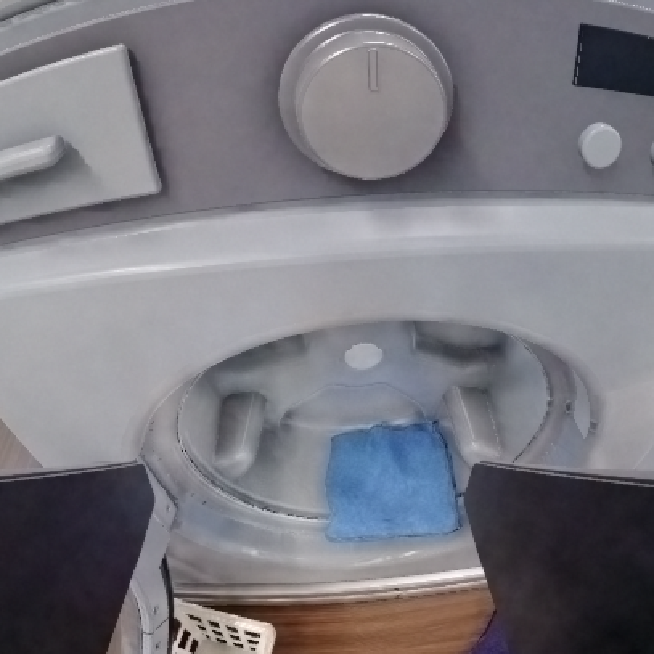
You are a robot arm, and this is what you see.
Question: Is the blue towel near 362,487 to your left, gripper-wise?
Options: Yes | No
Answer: No

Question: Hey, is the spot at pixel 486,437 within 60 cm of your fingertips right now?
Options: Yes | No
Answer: Yes

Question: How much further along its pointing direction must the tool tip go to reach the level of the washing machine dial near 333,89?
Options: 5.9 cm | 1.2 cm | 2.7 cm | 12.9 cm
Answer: 5.9 cm

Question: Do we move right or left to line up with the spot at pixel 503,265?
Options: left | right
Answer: right

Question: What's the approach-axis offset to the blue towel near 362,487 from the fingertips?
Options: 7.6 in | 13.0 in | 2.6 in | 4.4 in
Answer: 7.6 in

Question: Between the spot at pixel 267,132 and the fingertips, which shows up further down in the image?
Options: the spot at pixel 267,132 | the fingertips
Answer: the fingertips

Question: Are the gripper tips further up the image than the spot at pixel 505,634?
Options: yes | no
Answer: yes

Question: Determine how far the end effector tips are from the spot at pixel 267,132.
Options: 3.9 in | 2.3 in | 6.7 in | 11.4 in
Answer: 3.9 in

